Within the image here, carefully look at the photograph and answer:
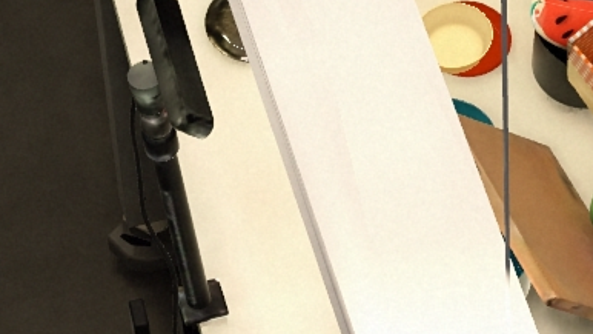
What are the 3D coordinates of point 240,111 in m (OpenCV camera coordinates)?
(-0.058, -0.057, 4.698)

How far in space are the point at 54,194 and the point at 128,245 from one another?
172 millimetres

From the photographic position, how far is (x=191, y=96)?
419.5 centimetres

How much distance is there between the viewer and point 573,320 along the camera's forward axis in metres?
4.521

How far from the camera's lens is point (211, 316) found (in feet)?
14.859

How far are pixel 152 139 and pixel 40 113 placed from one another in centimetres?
138.7

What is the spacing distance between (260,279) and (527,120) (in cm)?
33.4

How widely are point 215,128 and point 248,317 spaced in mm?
241

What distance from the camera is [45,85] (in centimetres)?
570.5

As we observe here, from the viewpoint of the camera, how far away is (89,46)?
5739 mm

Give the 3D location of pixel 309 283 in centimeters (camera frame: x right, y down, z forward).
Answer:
(1.3, 11.7, 456.3)

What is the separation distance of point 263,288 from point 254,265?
0.099 ft

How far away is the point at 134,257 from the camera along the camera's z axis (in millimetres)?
5462

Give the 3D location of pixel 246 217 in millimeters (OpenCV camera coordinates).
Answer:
(-51, 51, 4616)

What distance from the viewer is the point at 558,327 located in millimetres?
4518

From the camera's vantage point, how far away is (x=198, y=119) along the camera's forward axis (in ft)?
13.723

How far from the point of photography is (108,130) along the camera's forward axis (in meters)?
5.659
